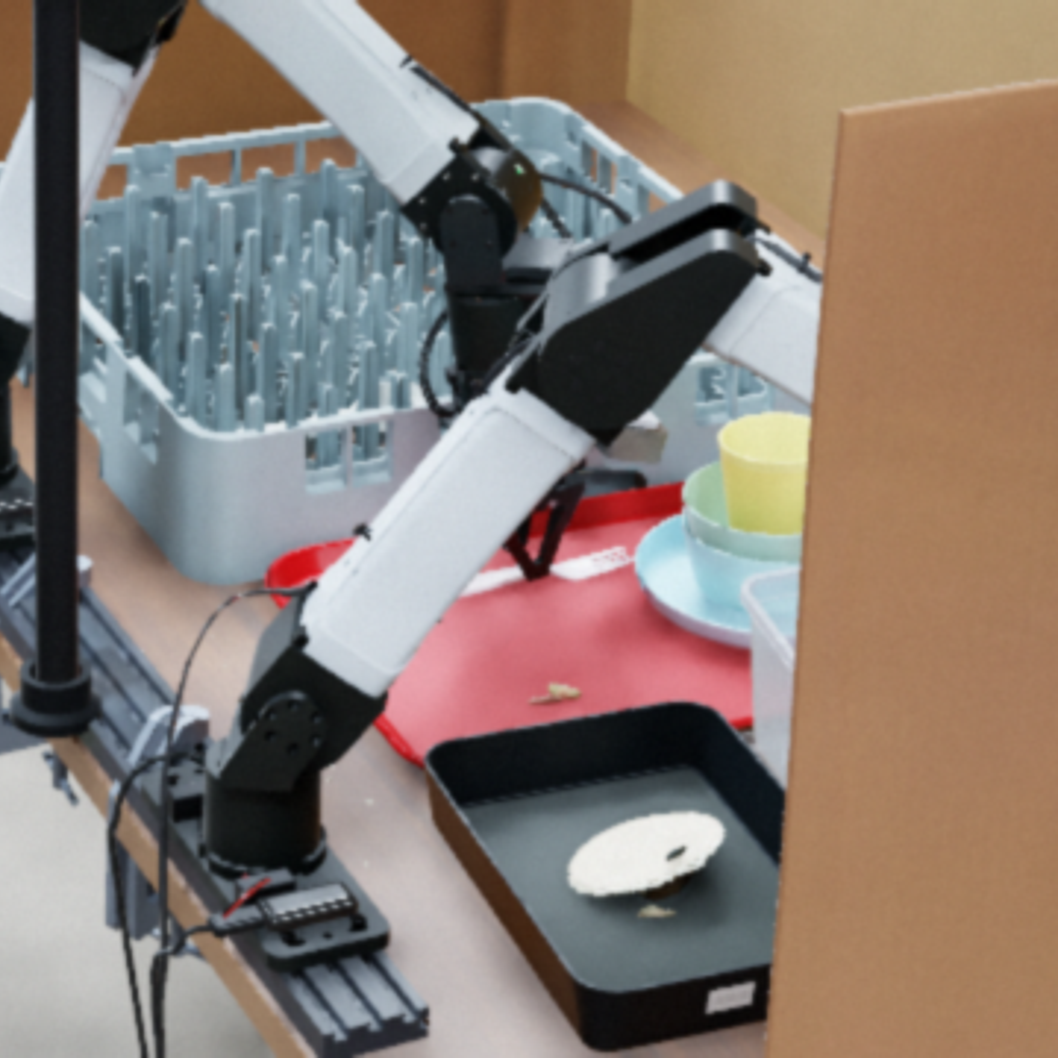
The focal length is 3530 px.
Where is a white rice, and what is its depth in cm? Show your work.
Position in the image: (639, 853)
Opposite edges: (570, 872), (722, 833)
Apparent span = √((722 − 570)² + (872 − 833)²) = 157 px
Actual span ≈ 8.9 cm
Distance = focal length × actual span / apparent span = 3530 × 8.9 / 157 = 200.1 cm
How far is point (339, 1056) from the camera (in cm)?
182.0
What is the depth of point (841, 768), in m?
1.337
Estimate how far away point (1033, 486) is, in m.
1.324
